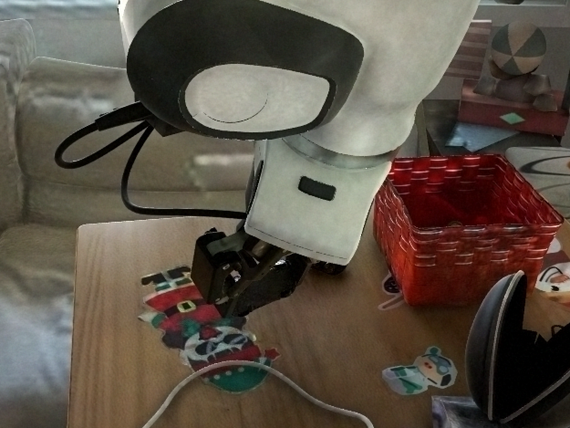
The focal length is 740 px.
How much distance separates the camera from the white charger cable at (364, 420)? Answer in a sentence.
It's about 0.503 meters away.
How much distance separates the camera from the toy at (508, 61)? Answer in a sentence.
It's about 1.953 meters away.
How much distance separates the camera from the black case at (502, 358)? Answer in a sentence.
It's about 0.544 meters away.
